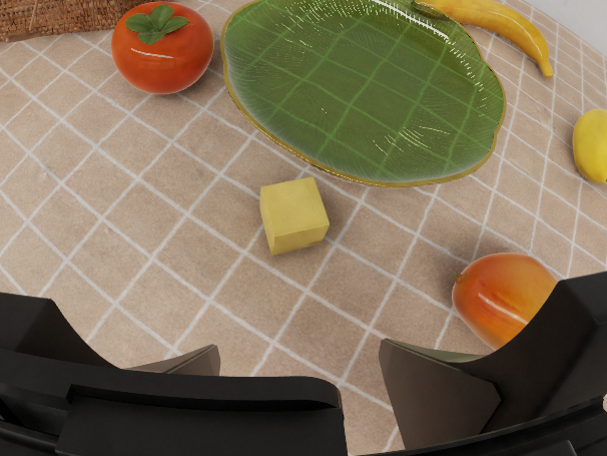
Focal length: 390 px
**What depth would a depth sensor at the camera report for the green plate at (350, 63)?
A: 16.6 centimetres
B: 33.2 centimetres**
B

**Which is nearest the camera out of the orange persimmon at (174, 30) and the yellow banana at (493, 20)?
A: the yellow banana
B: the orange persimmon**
B

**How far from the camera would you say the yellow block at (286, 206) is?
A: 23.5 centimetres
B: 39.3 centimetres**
A

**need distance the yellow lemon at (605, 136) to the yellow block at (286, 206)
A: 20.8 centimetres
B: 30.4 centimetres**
B

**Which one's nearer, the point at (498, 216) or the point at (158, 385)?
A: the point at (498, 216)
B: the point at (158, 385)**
B

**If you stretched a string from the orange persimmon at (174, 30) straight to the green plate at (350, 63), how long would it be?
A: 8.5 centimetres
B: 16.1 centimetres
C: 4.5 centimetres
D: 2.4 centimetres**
B

